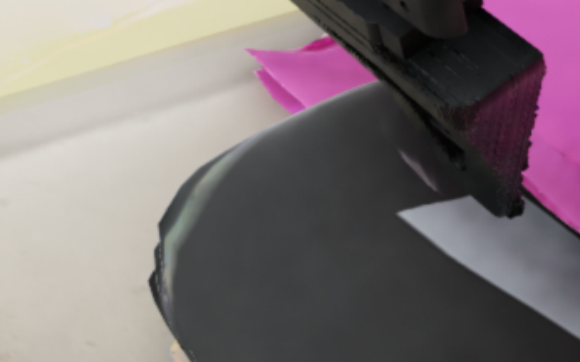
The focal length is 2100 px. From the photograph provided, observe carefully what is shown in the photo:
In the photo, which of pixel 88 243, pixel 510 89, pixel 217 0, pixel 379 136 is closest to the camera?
pixel 510 89

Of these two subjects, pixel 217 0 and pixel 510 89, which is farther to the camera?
pixel 217 0

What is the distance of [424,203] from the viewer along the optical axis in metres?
0.492

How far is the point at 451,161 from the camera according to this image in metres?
0.438

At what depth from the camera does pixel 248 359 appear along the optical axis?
0.460 metres

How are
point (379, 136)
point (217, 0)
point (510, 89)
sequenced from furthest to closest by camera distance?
point (217, 0), point (379, 136), point (510, 89)

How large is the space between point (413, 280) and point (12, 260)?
12.2 cm

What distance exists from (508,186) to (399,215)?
0.211 feet

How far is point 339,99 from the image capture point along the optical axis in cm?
51.3

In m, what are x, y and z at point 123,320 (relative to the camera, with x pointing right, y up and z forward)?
(-0.042, -0.035, 0.524)

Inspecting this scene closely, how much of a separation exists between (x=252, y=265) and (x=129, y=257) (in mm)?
73

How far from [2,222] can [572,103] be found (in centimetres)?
16.0

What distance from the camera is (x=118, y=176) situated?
566 mm

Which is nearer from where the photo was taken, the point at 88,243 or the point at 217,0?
the point at 88,243

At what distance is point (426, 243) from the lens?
0.481m

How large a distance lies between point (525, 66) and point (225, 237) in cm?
12.9

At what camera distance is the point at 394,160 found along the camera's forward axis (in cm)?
49.9

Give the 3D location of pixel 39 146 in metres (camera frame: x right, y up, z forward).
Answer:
(-0.069, 0.009, 0.576)

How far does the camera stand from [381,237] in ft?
1.575

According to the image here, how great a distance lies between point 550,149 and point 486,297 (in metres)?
0.036

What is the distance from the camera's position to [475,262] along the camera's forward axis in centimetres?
47.8

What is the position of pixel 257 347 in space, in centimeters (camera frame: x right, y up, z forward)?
(-0.7, -3.7, 46.1)
